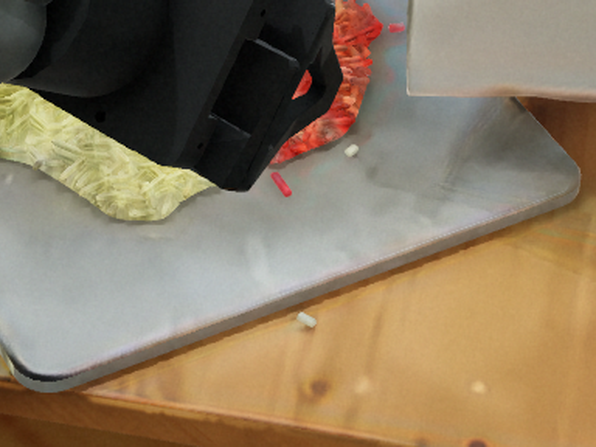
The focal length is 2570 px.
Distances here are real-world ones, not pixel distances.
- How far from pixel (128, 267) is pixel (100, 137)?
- Straight line: 65 millimetres.
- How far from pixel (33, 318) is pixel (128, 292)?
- Straight line: 39 millimetres.
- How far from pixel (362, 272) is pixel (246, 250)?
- Straight line: 48 millimetres.
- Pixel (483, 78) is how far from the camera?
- I'd estimate 1041 millimetres.
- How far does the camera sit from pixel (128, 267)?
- 1023 millimetres or so.
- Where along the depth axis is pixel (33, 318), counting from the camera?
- Approximately 1001 millimetres.
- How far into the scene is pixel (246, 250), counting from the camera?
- I'd say 1033 millimetres.
